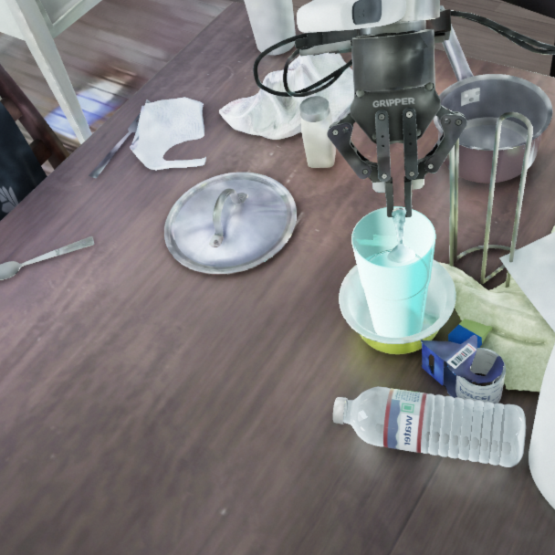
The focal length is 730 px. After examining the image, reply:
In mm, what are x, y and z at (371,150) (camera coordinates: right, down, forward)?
(140, -191, 1098)

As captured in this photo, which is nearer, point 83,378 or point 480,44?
point 83,378

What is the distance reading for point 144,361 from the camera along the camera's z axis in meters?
0.93

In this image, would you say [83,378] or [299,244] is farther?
[299,244]

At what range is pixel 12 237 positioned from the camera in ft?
3.63

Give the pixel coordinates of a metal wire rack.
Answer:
(453,168)

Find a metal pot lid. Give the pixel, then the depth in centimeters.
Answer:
(233, 237), 102.0 centimeters

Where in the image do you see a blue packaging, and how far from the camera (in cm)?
(458, 367), 79.1 cm

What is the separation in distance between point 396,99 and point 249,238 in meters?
0.38

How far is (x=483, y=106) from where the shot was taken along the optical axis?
106.6 cm

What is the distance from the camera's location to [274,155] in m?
1.12

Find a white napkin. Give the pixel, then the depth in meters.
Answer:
[167, 130], 1.184 meters

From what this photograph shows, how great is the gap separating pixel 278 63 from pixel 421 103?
635 mm

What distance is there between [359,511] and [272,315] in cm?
27.7

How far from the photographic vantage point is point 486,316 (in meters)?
0.84

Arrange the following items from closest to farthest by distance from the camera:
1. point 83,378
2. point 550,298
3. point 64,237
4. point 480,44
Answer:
point 550,298, point 83,378, point 64,237, point 480,44

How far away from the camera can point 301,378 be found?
878 millimetres

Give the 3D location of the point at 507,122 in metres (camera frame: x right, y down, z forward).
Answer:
(0.334, -0.226, 1.071)

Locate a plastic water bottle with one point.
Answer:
[455,416]

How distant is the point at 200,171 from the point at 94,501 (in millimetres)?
529

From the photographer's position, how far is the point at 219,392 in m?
0.88

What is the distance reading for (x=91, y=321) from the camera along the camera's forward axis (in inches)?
38.63
